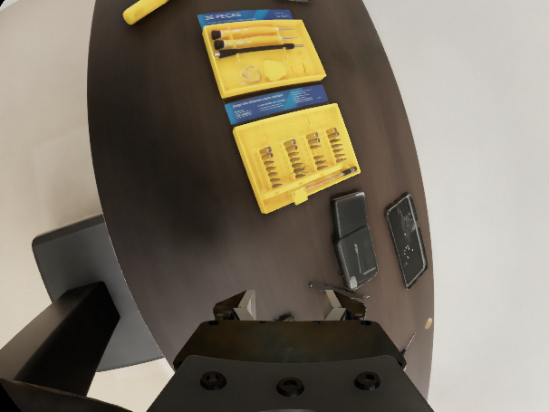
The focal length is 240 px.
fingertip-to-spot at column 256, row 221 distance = 113 millimeters
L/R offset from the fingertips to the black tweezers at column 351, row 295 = right: 90 millimeters
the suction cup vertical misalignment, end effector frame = up: 237 millimeters
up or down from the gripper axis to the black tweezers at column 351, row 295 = down
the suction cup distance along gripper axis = 58 millimeters
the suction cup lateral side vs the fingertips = left
